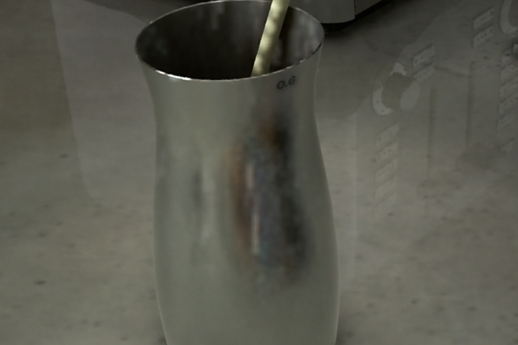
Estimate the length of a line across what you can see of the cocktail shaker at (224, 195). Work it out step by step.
Physical size: about 7.8 cm
Edges: (153, 200), (329, 189)
Size in pixels = sqrt((329 - 153)^2 + (200 - 189)^2) = 176 px
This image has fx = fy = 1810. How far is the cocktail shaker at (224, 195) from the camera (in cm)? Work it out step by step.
Distance = focal length * physical size / size in pixels = 1810 * 7.8 / 176 = 80.2 cm
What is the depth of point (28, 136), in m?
1.06
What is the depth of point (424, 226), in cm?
94.5
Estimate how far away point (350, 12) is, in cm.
112.9
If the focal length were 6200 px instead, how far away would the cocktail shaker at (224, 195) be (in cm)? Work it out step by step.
Distance = focal length * physical size / size in pixels = 6200 * 7.8 / 176 = 274.8 cm
